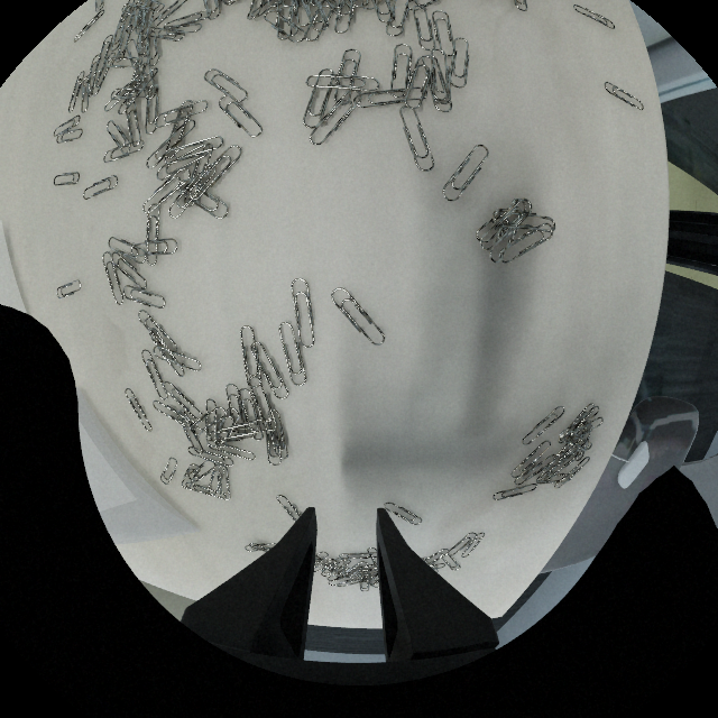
<question>Depth ordering question: point (349, 569) in front of point (647, 451) relative to the camera? True or false?</question>
<answer>True</answer>
<question>I'm wondering how far point (647, 451) is from point (399, 588). (in millimeters)</question>
<answer>700 millimetres</answer>
<question>Checking: how far is point (401, 674) from my camera right now? (in millimeters)</question>
<answer>37 millimetres</answer>
<question>What distance is point (549, 475) from the camera at? (in millimeters)</question>
<answer>146 millimetres</answer>
<question>Judge whether point (399, 588) lies more than 40 millimetres away from the camera. True or false?</question>
<answer>True</answer>
<question>Depth check: is point (594, 552) in front of point (65, 491) from the camera's point of view? True or false?</question>
<answer>False</answer>
